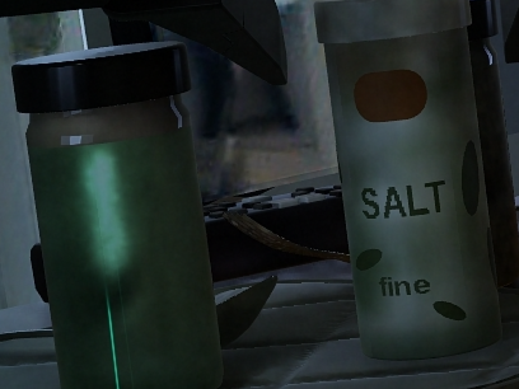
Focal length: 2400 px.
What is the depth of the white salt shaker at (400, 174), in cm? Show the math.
Physical size ≈ 3.8 cm
Edges: (340, 182), (483, 164)
Apparent size = √((483 - 340)² + (182 - 164)²) = 144 px
Distance = focal length · physical size / apparent size = 2400 · 3.8 / 144 = 63.3 cm
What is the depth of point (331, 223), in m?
0.833
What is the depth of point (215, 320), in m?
0.616
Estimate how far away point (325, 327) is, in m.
0.692
